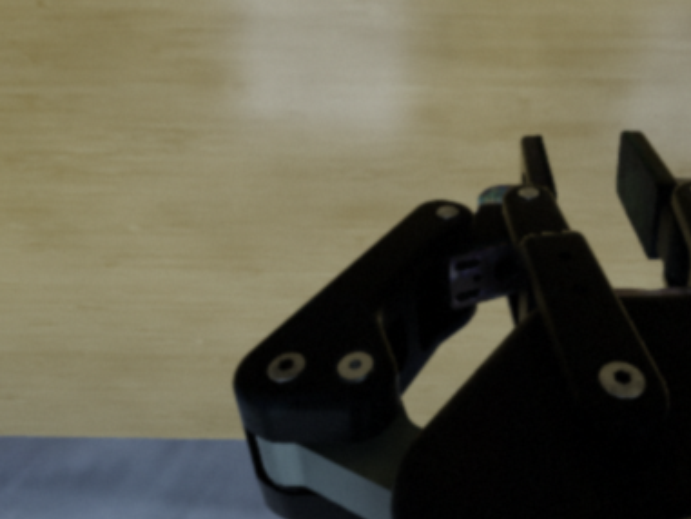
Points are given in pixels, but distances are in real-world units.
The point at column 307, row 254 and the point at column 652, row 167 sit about 242 mm from each other.
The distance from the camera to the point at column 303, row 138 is 283 mm.
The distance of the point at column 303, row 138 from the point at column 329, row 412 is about 216 mm.
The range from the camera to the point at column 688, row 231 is 99 mm.
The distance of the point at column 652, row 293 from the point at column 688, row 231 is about 21 mm.
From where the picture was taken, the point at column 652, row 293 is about 90 mm away.
